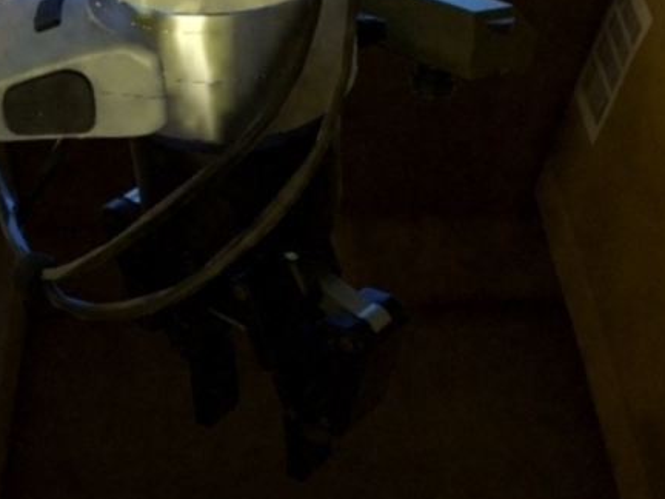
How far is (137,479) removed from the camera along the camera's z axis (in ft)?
2.54

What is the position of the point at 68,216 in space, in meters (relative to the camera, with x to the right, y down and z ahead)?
(-0.149, -0.019, 0.817)

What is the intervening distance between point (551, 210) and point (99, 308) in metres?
0.37

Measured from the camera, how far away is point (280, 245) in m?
0.51

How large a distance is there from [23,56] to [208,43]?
6.5cm

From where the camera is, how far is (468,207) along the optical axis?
0.84 meters

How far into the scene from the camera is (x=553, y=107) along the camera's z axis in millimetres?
802

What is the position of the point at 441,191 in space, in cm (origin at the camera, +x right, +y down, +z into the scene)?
(6.2, -3.3, 82.9)

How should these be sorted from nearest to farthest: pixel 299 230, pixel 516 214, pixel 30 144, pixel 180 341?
pixel 299 230
pixel 180 341
pixel 30 144
pixel 516 214

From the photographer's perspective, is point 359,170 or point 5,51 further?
point 359,170

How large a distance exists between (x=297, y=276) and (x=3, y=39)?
13.1 centimetres

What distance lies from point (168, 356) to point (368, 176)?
159 millimetres

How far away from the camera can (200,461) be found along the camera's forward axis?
785 mm

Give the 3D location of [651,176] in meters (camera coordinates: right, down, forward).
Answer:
(0.147, -0.034, 0.678)

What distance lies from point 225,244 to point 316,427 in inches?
3.92

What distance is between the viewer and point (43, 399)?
0.82 meters

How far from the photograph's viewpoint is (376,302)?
1.721ft

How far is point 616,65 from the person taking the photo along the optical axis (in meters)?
0.74

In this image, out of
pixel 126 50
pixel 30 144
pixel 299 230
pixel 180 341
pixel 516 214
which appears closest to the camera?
pixel 126 50

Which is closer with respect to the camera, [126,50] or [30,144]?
[126,50]

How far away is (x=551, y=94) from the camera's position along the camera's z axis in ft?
2.61

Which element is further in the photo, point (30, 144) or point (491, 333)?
point (491, 333)

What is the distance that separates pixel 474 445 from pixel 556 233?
0.12m
